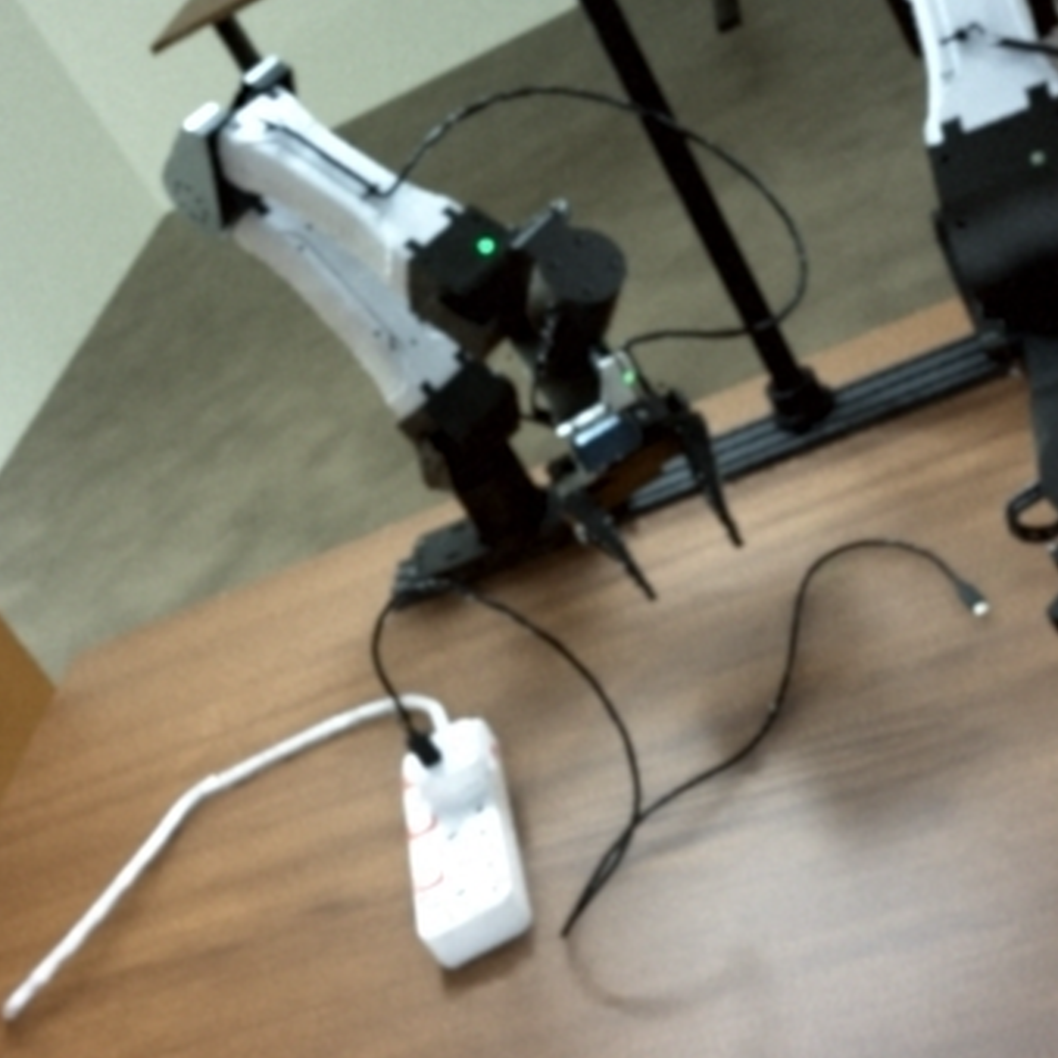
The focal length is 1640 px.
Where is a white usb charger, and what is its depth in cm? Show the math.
Position in the image: (472, 747)
Edge pixels: (415, 786), (492, 747)
Size in pixels = √((492 − 415)² + (786 − 747)²) = 86 px
Physical size ≈ 5.6 cm
Distance from the camera = focal length × physical size ÷ size in pixels = 1640 × 5.6 ÷ 86 = 106.8 cm
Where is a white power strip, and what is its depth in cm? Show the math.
Position in the image: (469, 875)
Edge pixels: (412, 854), (514, 834)
Size in pixels = √((514 − 412)² + (854 − 834)²) = 104 px
Physical size ≈ 6.7 cm
Distance from the camera = focal length × physical size ÷ size in pixels = 1640 × 6.7 ÷ 104 = 105.7 cm
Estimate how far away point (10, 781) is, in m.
1.474
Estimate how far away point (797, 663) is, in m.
1.061
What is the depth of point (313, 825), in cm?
118.6
